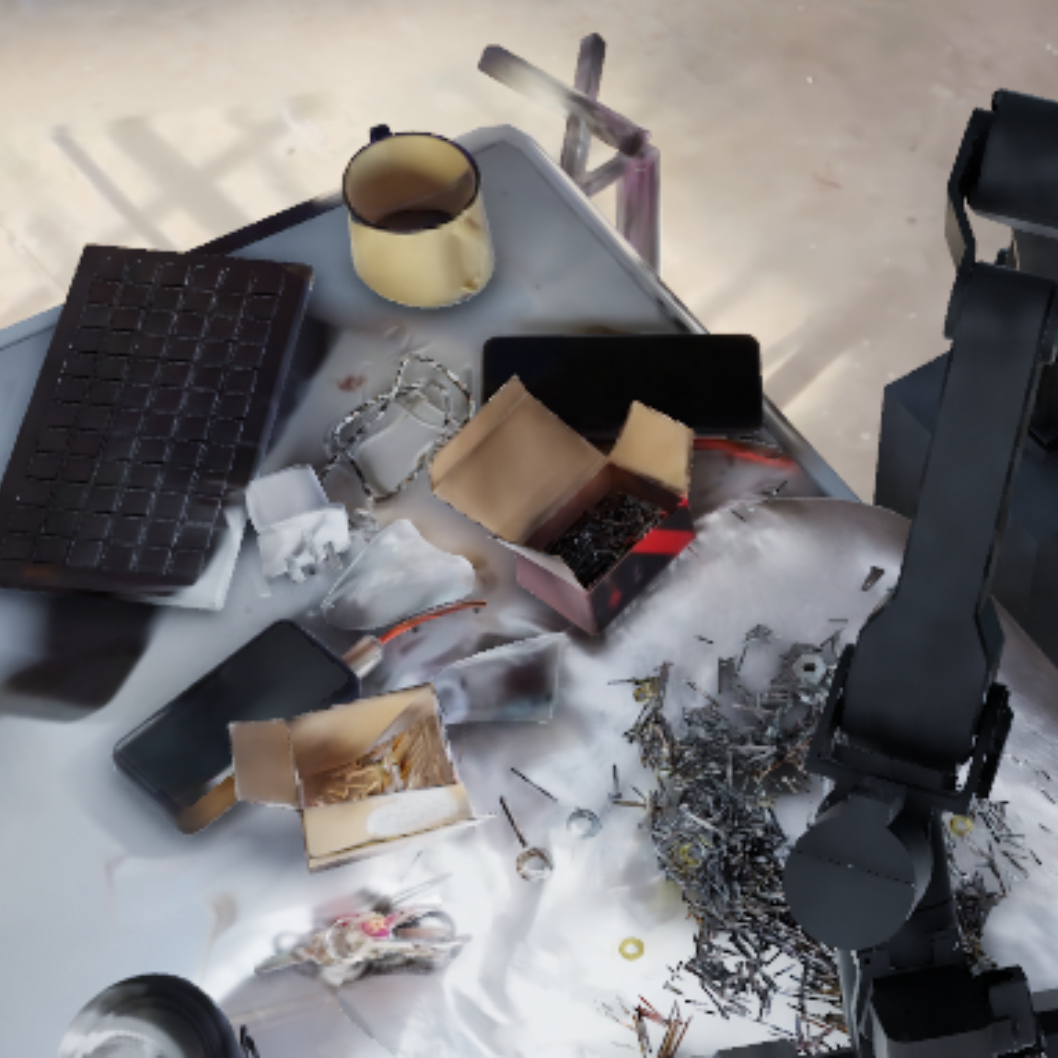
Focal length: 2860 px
depth of the yellow enamel mug = 5 ft
the open cardboard box at (327, 827) range from camera = 5 ft
